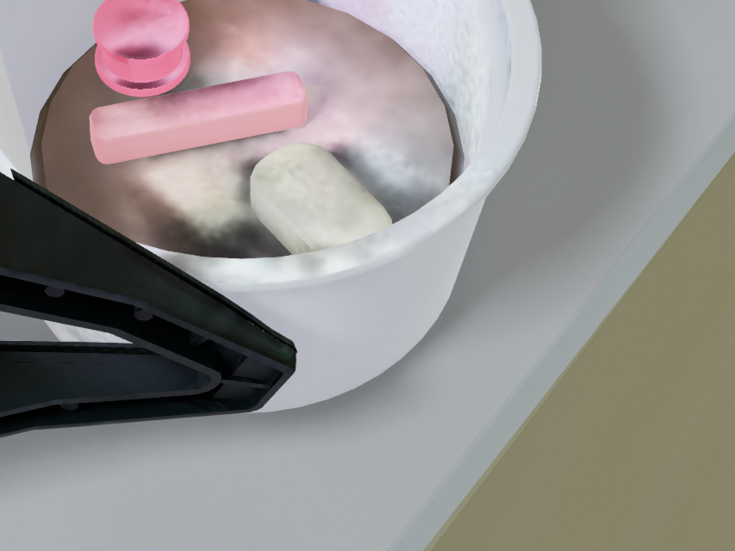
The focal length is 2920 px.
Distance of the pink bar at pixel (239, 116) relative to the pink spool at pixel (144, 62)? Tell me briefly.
About 1.8 centimetres, straight-line.
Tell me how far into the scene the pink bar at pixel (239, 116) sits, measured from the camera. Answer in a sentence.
I'd estimate 47.8 centimetres.
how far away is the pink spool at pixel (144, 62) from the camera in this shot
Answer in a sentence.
That's 48.1 centimetres.
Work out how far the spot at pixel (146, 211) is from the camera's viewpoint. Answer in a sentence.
The depth is 47.3 centimetres.
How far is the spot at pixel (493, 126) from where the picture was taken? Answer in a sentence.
That's 46.7 centimetres.
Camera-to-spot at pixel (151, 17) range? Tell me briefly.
About 48.5 centimetres from the camera.
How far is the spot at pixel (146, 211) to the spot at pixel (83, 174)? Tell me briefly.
About 1.3 centimetres apart.
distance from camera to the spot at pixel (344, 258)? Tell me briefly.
Roughly 43.6 centimetres from the viewpoint.
